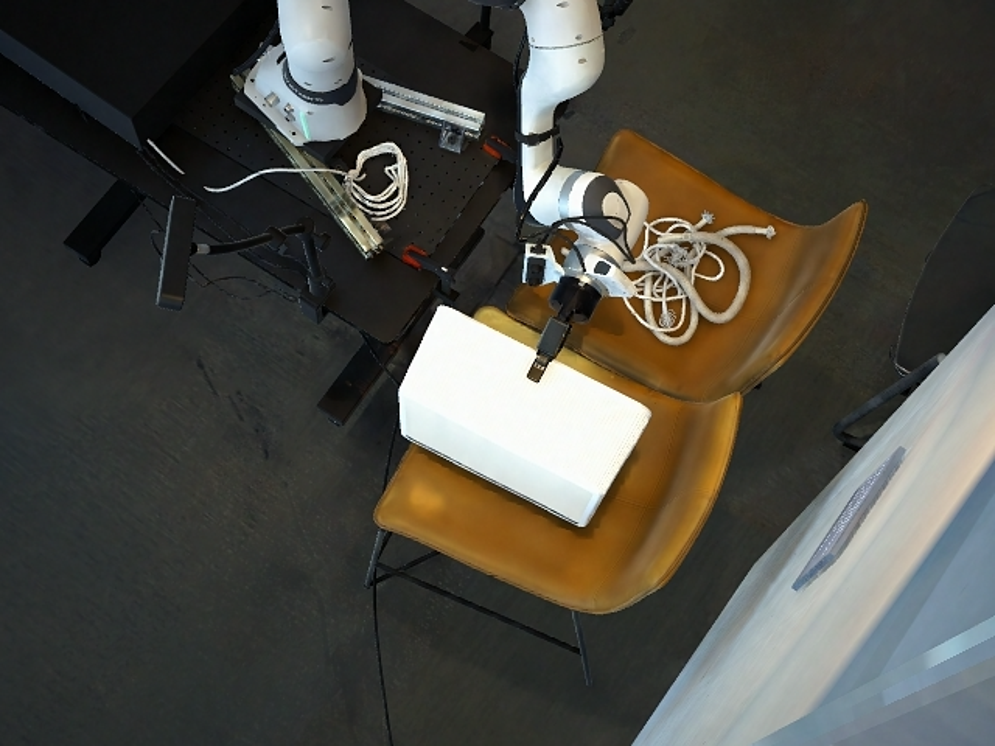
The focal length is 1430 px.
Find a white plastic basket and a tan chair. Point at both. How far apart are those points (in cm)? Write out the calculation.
White plastic basket: at (467, 387), depth ≈ 223.5 cm
Tan chair: at (823, 255), depth ≈ 243.4 cm
Gap across the image ≈ 64.3 cm
Depth gap = 243.4 - 223.5 = 19.9 cm
Total distance = √(gap across the image² + depth gap²) = √(64.3² + 19.9²) = 67.3 cm
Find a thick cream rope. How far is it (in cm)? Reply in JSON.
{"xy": [720, 241], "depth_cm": 265.0}
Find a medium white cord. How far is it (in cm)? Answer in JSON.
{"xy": [664, 316], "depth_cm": 260.5}
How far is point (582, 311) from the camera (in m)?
2.240
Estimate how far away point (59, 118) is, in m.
2.594
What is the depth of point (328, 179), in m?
2.523
